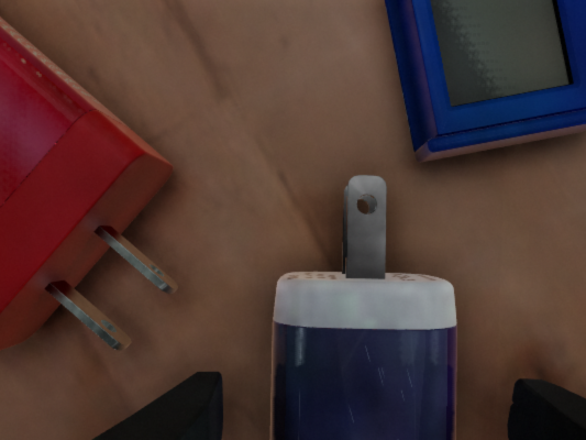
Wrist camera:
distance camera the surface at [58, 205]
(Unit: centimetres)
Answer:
Around 9.8 centimetres
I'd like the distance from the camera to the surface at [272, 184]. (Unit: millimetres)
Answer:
Around 124 millimetres
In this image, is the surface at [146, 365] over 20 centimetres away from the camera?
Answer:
No
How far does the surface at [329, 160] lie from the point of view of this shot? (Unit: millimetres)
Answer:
Around 124 millimetres
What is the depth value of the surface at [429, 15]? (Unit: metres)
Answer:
Around 0.109 metres
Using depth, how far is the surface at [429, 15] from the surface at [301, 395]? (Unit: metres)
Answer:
Around 0.067 metres
